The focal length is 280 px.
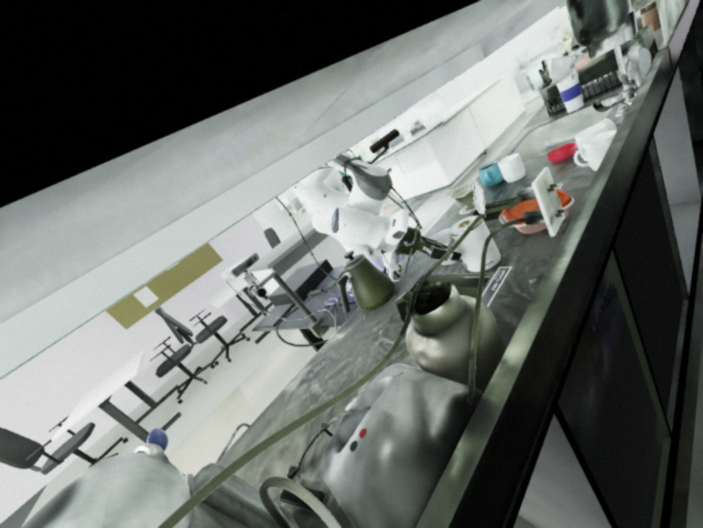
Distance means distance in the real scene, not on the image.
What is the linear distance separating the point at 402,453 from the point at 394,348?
0.428 ft

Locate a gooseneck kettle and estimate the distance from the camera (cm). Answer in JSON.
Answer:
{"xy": [367, 288], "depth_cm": 89.1}

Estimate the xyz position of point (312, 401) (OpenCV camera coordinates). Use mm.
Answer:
(-99, 352, 705)

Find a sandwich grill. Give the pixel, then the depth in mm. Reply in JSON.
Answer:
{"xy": [378, 473], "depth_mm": 357}

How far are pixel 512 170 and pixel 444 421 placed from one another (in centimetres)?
107.0

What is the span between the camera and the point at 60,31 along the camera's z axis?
0.134 metres

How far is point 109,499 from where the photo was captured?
24.8 cm

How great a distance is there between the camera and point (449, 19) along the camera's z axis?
1.106 ft

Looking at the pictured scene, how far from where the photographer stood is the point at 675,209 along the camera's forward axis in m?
1.522

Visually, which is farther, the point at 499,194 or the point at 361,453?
the point at 499,194

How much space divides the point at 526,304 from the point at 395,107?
54.5 centimetres

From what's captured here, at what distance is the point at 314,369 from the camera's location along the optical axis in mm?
820

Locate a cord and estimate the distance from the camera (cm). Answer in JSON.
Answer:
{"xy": [283, 433], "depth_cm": 25.8}

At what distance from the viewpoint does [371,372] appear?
350 mm

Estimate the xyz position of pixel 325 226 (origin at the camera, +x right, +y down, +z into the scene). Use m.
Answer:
(-0.116, -0.165, 1.229)

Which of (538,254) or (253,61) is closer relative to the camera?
(253,61)

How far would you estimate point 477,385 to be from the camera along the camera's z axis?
0.459m

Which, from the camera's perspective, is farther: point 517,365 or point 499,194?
point 499,194

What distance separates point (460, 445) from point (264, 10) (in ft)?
1.507

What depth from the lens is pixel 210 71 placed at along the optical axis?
0.171 metres
